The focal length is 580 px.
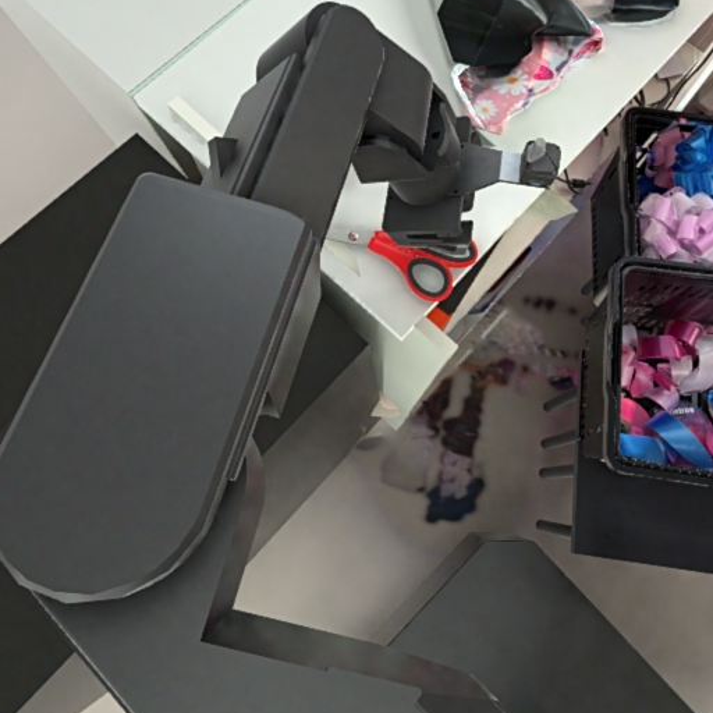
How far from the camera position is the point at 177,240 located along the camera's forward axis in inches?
9.74

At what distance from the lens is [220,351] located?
0.24m

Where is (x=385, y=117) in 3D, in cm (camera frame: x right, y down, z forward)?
(1.7, -14.8, 34.4)

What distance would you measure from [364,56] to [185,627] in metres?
0.29

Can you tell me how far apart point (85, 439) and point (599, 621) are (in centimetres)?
103.6

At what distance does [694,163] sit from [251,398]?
0.82 meters

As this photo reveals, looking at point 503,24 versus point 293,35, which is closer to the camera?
point 293,35

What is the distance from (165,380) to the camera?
0.23 m

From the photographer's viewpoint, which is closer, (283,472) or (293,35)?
(293,35)

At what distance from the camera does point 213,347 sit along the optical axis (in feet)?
0.78

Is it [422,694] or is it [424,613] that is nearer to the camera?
[422,694]

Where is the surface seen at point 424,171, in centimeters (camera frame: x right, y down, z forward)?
(4.6, -12.7, 38.3)

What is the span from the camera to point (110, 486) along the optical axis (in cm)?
22.1

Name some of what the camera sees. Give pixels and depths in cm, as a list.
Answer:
- pink floral wrapping (546,63): 62.4 cm

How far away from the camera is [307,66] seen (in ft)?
0.98

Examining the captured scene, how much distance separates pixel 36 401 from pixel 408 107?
266 mm

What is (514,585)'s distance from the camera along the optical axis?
3.401ft

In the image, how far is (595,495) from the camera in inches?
35.65
